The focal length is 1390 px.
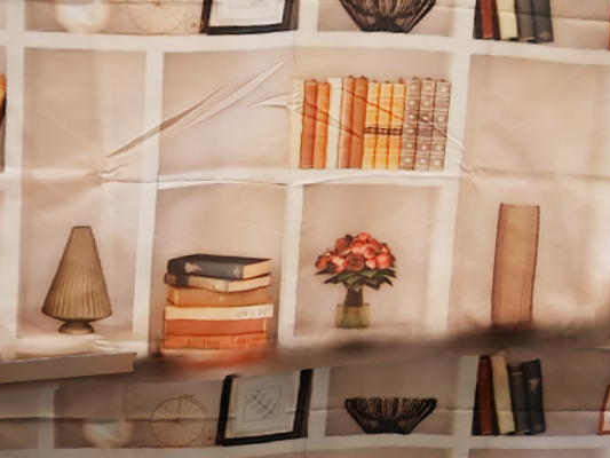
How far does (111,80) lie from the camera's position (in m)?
1.543

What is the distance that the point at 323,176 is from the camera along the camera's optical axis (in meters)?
1.621

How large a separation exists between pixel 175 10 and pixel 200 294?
332mm

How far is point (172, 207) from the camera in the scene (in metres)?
1.601

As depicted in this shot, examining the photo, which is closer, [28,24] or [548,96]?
[28,24]

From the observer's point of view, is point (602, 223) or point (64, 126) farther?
point (602, 223)

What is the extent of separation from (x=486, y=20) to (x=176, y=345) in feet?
1.721

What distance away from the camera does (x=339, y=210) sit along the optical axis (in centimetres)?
163.6

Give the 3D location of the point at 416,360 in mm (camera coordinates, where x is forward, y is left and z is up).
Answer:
(1701, -135, -160)

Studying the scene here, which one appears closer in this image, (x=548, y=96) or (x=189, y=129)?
(x=189, y=129)

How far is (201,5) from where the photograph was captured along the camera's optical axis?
1.533 metres

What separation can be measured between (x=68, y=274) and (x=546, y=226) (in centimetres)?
57.9

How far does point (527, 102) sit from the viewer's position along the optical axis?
5.487 feet

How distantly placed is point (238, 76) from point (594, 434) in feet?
2.169

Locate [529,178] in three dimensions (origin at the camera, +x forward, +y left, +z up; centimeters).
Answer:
(168.6, -27.1, 6.2)

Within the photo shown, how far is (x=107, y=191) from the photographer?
5.121 feet

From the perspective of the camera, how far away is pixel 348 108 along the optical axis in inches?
63.32

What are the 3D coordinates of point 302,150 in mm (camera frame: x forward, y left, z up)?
(1612, 3, 91)

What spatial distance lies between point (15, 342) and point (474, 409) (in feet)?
1.857

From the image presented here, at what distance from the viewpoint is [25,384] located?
1619 mm

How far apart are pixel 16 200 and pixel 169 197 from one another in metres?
0.173
